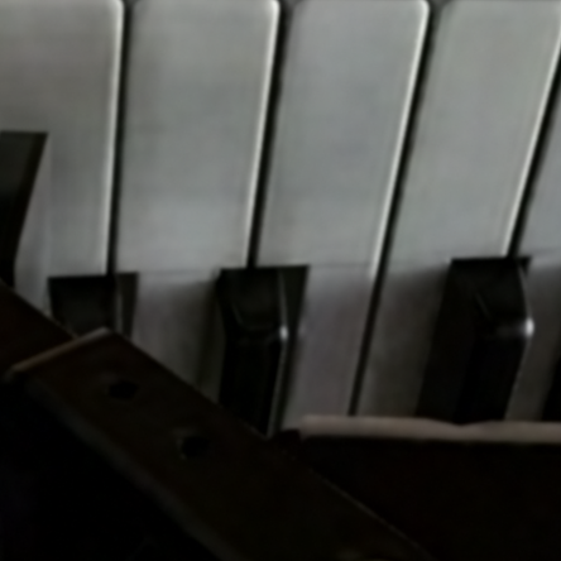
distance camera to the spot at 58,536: 3.8 inches
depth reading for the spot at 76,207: 6.7 inches
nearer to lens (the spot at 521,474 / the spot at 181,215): the spot at 521,474
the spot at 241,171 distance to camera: 6.9 inches
